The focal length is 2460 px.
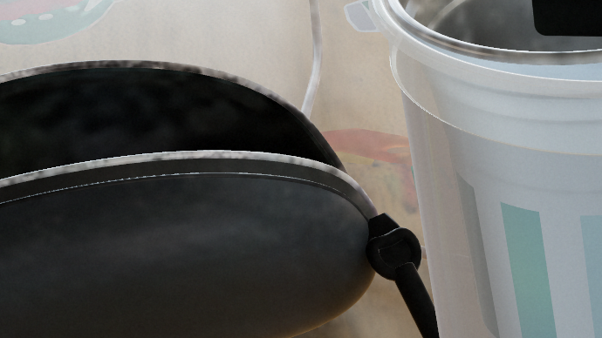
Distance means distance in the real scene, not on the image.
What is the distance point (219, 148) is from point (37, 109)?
2.18 inches

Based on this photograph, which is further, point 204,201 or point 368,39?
point 368,39

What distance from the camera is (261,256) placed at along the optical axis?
646 mm

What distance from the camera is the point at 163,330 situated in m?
0.653

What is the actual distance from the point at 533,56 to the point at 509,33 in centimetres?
8.7

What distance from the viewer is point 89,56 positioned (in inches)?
34.50

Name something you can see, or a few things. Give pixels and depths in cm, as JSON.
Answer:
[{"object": "white charging cable", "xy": [319, 61], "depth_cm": 83.3}]

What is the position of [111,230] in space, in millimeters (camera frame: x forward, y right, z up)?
(631, -49, -16)

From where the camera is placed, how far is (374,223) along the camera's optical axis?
0.679 m

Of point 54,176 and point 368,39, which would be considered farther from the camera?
point 368,39

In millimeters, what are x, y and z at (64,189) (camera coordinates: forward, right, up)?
(635, -61, -5)

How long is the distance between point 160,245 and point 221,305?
0.029 meters

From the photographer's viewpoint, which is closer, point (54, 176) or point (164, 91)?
point (54, 176)

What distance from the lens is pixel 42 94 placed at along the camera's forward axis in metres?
0.717

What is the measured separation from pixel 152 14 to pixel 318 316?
254 mm

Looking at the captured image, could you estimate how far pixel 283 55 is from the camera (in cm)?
86.4

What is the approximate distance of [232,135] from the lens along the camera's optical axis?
732 mm

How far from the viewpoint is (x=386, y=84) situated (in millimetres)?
838
